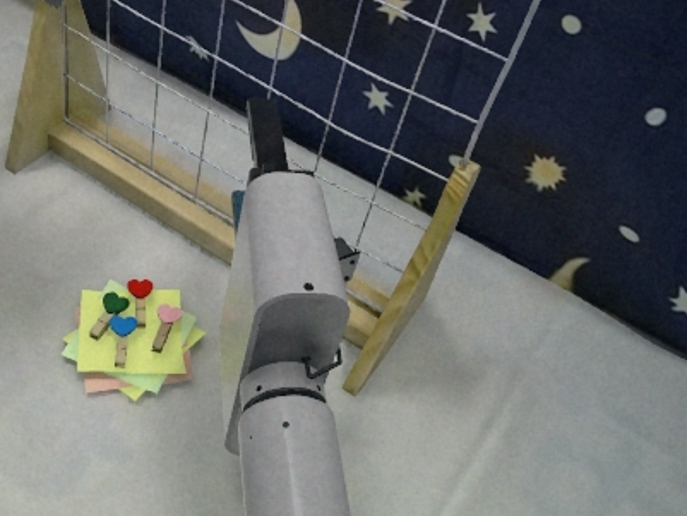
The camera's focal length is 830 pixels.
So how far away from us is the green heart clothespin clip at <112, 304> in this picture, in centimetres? 62.0 centimeters
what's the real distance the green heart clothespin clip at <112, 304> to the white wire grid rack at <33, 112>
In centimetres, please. 19.4 centimeters
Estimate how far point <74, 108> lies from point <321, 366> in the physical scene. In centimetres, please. 41.7 centimeters
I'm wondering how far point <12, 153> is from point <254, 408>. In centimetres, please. 40.3 centimeters
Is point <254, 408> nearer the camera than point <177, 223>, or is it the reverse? point <254, 408>
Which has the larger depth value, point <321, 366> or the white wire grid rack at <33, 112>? the white wire grid rack at <33, 112>
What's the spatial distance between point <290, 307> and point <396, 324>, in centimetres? 21.1 centimeters
